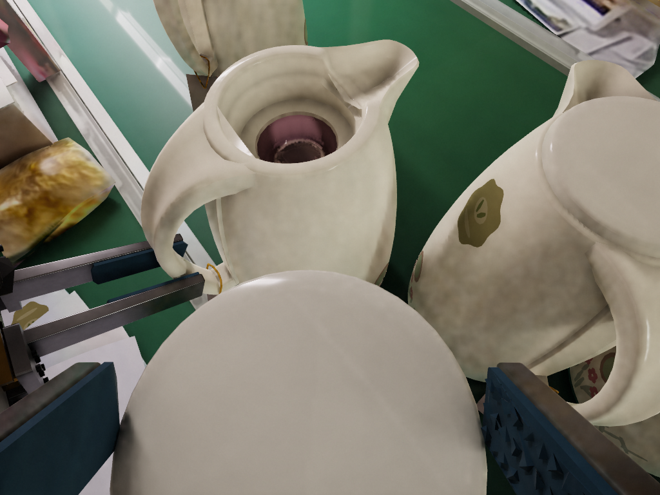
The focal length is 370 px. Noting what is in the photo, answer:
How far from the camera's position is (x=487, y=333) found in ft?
0.754

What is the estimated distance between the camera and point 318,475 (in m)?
0.078

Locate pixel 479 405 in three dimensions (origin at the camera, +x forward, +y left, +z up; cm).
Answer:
(30.3, -12.2, -12.9)

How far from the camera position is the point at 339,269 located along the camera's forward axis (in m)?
0.231

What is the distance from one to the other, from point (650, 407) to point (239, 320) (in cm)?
18.2

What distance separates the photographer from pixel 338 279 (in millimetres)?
105

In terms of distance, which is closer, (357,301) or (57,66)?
(357,301)

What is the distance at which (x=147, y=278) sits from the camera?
1.217 feet

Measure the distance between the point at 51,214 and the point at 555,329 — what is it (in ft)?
1.439

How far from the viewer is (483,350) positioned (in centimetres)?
24.8

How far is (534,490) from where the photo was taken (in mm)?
64

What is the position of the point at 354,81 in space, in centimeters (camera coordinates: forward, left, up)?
(21.4, -1.4, 9.5)

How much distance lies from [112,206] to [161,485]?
15.70 inches

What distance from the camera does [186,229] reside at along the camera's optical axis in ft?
1.280

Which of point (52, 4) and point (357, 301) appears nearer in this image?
point (357, 301)

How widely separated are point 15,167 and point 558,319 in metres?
0.481

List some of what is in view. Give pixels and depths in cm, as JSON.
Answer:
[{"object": "white pitcher", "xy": [265, 164], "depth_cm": 17.2}]

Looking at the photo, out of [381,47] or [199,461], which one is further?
[381,47]
